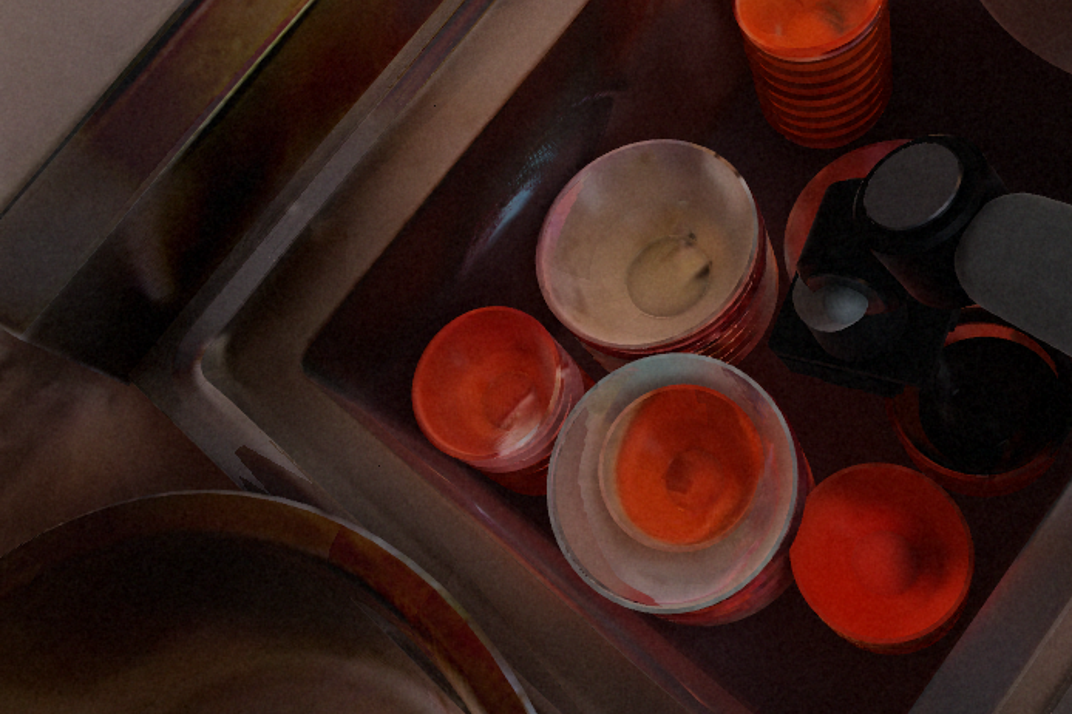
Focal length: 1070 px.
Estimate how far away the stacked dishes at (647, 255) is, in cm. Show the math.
Actual span ≈ 15.5 cm
Edge pixels: (647, 141), (647, 347)
Span in the image = 347 − 141 = 206 px
Depth = focal length × actual span ÷ span in the image = 1070 × 15.5 ÷ 206 = 80.5 cm
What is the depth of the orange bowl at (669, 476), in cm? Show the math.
Actual span ≈ 10.9 cm
Edge pixels: (681, 385), (681, 551)
Span in the image = 551 − 385 = 166 px
Depth = focal length × actual span ÷ span in the image = 1070 × 10.9 ÷ 166 = 70.3 cm
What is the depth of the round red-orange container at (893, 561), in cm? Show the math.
Actual span ≈ 10.9 cm
Edge pixels: (856, 638), (911, 469)
Span in the image = √((911 − 856)² + (638 − 469)²) = 178 px
Depth = focal length × actual span ÷ span in the image = 1070 × 10.9 ÷ 178 = 65.5 cm
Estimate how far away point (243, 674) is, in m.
0.712
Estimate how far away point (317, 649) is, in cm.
69.7
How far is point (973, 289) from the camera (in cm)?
45.2
